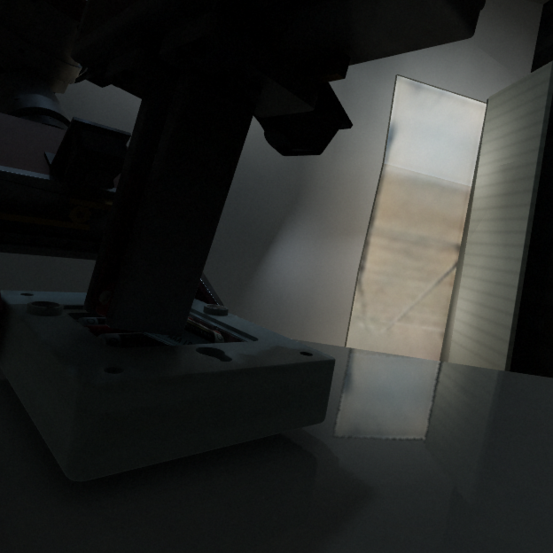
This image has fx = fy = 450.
* **the spot at [67, 499] camera depth:** 4 in
* **camera depth of the spot at [128, 159]:** 5 in
* **lens-to-spot at [217, 164] distance:** 5 in
* **the spot at [54, 23] depth estimate:** 13 in
* **camera range to the spot at [473, 440]:** 7 in
